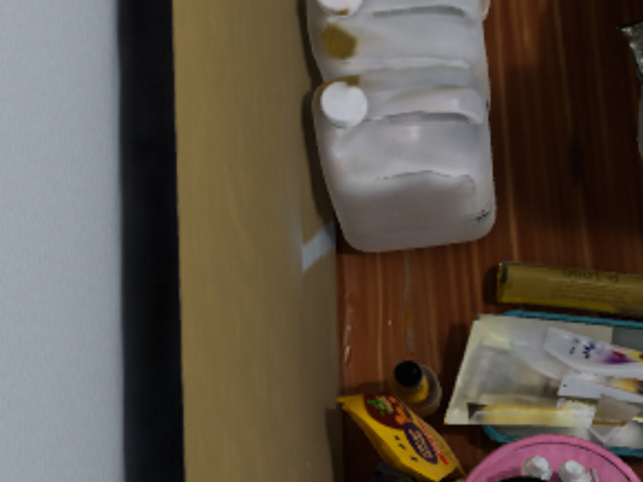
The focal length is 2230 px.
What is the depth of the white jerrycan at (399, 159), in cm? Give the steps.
True span ≈ 18.1 cm
Opposite edges: (322, 168), (490, 149)
Apparent span = √((490 - 322)² + (168 - 149)²) = 169 px
Distance from the camera = focal length · true span / apparent span = 2230 · 18.1 / 169 = 238.8 cm
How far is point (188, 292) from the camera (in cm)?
160.2
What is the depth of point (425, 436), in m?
2.43
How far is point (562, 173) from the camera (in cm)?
265.1
